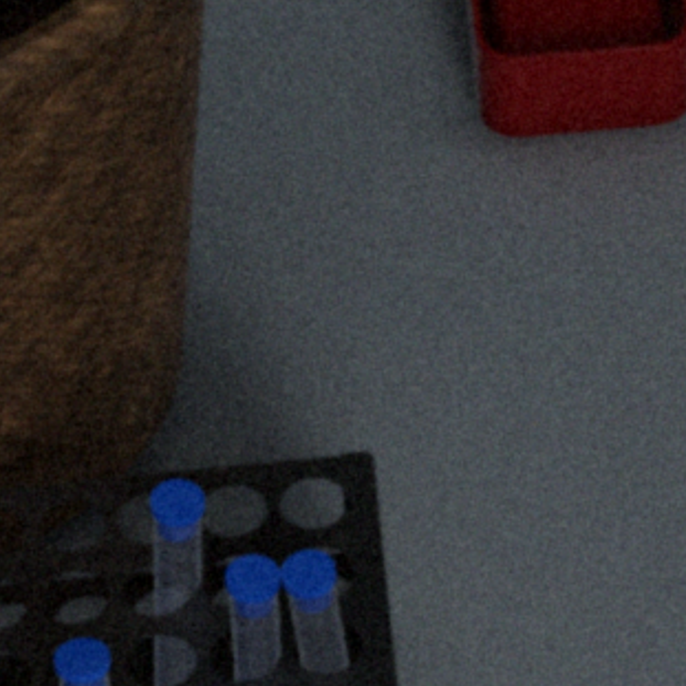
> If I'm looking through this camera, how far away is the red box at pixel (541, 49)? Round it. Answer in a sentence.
That's 1.6 m.
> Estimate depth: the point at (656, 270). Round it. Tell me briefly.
Around 1.6 m.
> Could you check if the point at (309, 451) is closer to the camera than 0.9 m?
no
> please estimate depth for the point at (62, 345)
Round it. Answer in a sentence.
The point at (62, 345) sits about 1.4 m away.
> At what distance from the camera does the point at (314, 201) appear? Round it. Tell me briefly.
1.6 m or so.
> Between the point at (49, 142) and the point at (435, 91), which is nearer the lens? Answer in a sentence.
The point at (49, 142) is the nearer one.
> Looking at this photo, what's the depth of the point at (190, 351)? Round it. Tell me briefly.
Roughly 1.5 m.
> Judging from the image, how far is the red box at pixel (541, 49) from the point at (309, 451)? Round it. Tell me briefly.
Somewhere around 0.2 m.
